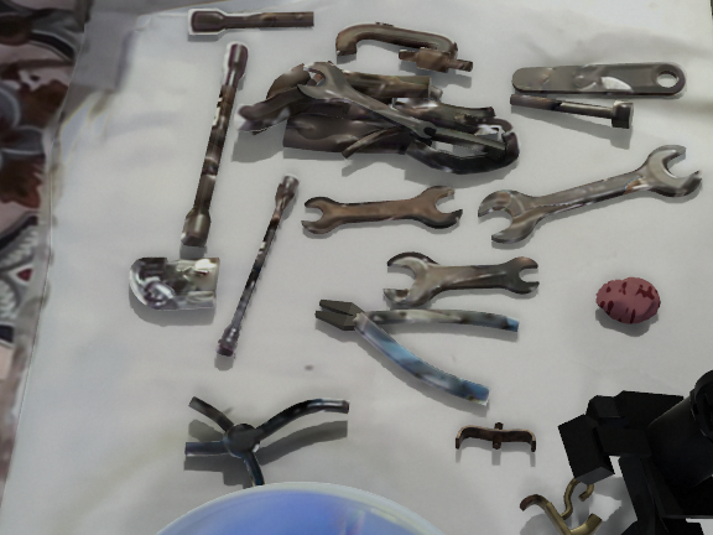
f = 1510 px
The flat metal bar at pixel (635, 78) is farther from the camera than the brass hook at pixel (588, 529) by 22 cm.
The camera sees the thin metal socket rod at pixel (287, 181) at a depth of 136 cm.
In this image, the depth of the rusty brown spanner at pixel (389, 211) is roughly 135 cm.
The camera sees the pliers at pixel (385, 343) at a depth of 128 cm.
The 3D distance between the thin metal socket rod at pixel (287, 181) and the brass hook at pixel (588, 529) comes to 41 cm.
